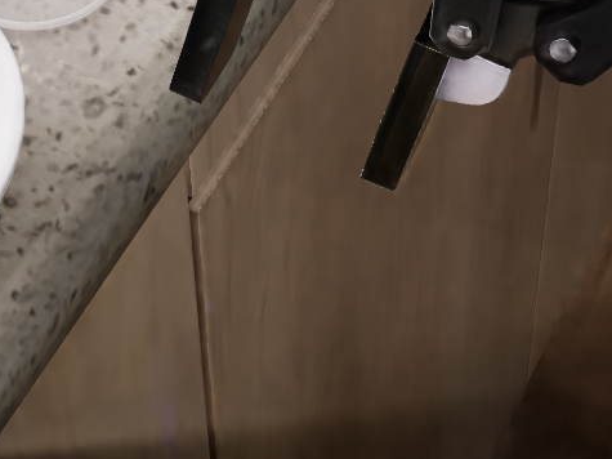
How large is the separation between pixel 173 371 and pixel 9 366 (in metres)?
0.208

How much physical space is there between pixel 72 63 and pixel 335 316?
0.345 m

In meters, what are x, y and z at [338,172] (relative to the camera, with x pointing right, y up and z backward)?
(0.013, 0.023, -0.898)

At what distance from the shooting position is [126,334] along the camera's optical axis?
0.736m

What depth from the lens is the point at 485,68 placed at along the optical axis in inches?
16.36

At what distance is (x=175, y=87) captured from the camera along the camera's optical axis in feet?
1.440

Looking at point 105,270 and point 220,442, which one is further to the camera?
point 220,442

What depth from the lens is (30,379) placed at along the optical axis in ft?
1.969

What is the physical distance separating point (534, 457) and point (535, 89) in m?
0.452

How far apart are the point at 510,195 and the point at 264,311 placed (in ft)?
1.255

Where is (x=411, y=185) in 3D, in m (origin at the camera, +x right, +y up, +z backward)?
(0.048, 0.020, -1.015)

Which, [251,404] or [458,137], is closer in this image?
[251,404]

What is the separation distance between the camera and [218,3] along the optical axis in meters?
0.424

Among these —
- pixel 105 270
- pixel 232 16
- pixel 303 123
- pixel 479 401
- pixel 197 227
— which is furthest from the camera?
pixel 479 401

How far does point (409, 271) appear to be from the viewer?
1066mm

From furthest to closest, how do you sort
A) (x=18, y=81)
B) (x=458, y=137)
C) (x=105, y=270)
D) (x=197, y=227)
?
(x=458, y=137) > (x=197, y=227) > (x=105, y=270) > (x=18, y=81)

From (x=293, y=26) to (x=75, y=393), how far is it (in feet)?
0.531

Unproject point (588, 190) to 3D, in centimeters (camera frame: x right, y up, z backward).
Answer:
(18.3, 2.5, -145.5)

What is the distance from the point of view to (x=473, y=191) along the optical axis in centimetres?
113.7

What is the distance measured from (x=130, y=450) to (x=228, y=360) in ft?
0.261

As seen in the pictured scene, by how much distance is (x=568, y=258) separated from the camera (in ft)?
4.835

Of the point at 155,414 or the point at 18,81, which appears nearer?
the point at 18,81

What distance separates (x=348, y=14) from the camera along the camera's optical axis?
0.839 meters
